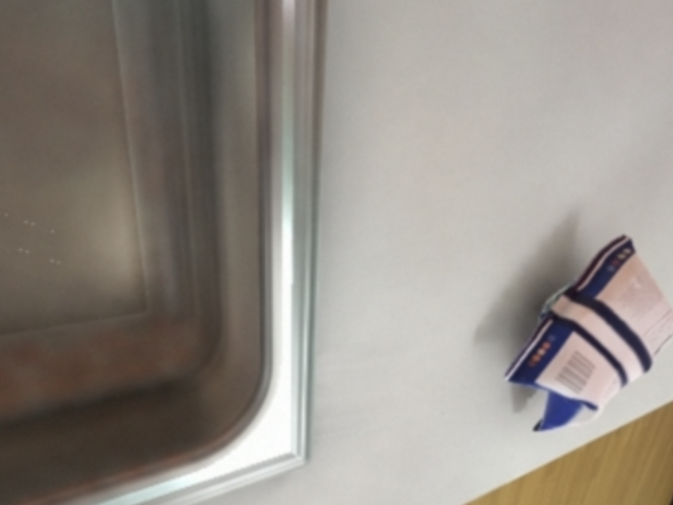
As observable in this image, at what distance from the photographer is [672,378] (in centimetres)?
55.9

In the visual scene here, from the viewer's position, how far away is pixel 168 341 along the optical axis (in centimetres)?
28.5

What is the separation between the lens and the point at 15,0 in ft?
0.689

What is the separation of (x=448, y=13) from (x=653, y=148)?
0.820 feet

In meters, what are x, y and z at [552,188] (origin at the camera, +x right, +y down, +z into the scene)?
(0.148, -0.042, 0.325)

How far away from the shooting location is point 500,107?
275 millimetres

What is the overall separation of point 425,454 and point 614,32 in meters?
0.324

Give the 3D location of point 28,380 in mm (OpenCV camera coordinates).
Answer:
(-205, 85, 232)

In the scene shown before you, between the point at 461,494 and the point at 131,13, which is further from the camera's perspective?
the point at 461,494

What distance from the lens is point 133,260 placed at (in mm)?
268

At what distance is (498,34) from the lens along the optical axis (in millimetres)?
261

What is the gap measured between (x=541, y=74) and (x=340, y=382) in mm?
229

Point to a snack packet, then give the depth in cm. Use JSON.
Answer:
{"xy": [631, 317], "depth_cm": 31.1}

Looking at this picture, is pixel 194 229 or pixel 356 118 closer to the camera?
pixel 356 118

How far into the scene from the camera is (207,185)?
0.258 m

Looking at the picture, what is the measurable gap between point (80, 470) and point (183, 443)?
0.179 ft

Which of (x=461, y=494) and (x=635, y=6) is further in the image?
(x=461, y=494)

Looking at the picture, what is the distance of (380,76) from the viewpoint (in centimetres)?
22.2
